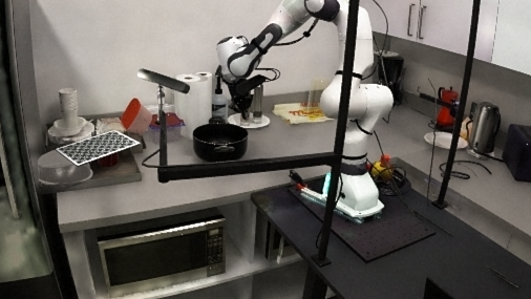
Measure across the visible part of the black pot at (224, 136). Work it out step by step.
True span ≈ 23.1 cm
Edges: (193, 139), (247, 139)
Span in pixels = 247 - 193 = 54 px
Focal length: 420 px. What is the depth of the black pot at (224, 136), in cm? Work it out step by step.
Depth = focal length * true span / span in pixels = 420 * 23.1 / 54 = 179.7 cm
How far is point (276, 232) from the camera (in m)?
1.739
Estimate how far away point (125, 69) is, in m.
2.017
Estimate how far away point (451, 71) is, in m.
2.211
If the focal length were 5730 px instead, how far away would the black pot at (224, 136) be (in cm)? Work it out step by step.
Depth = focal length * true span / span in pixels = 5730 * 23.1 / 54 = 2451.2 cm
